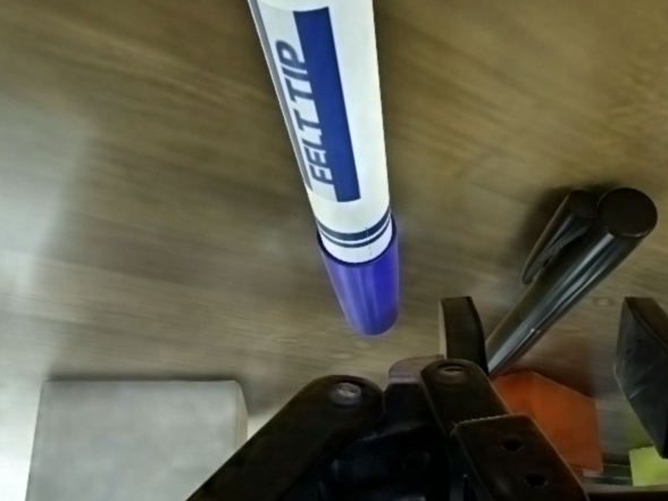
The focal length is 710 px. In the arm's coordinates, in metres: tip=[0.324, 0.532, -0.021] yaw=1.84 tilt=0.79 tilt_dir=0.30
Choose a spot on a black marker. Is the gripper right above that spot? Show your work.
Black marker: at (498, 351)
Going straight down, the gripper lands at: (538, 303)
Gap right in the picture: about -0.005 m
Gap up in the picture: about -0.040 m
Picture right, in the arm's axes = (cos(yaw), sin(yaw)) = (cos(1.84), sin(1.84)) = (-0.266, 0.964)
Picture up, in the arm's axes = (-sin(yaw), cos(yaw)) = (-0.964, -0.266)
Move = gap right * picture right + gap up * picture up = -0.005 * (-0.266, 0.964) + (-0.040) * (-0.964, -0.266) = (0.040, 0.006) m
Goal = tip + move = (0.324, 0.532) + (0.040, 0.006) = (0.364, 0.538) m
Length of the move = sqrt(0.040^2 + 0.006^2) = 0.040 m
Lined up (within 0.02 m)? 0.040 >= 0.02, so no
